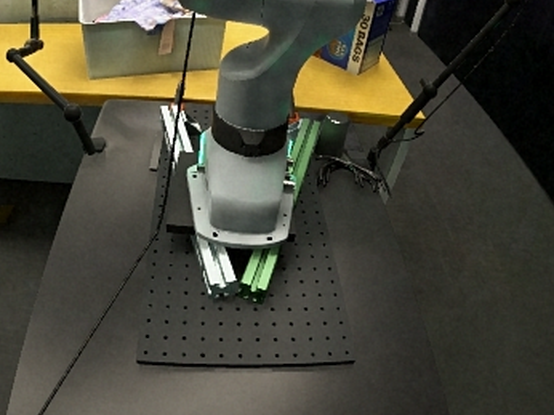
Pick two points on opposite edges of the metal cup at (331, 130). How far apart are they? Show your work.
True size ≈ 9.5 cm
Opposite edges: (327, 155), (336, 110)
Size in pixels = √((336 - 327)² + (155 - 110)²) = 46 px
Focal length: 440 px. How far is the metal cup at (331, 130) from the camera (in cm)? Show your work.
Distance from the camera = focal length × true size / size in pixels = 440 × 9.5 / 46 = 90.9 cm
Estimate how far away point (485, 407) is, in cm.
116.7
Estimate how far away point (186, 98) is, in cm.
106.7
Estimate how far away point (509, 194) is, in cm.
206.4
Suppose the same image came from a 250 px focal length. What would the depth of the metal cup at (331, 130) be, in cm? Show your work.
Distance from the camera = focal length × true size / size in pixels = 250 × 9.5 / 46 = 51.6 cm
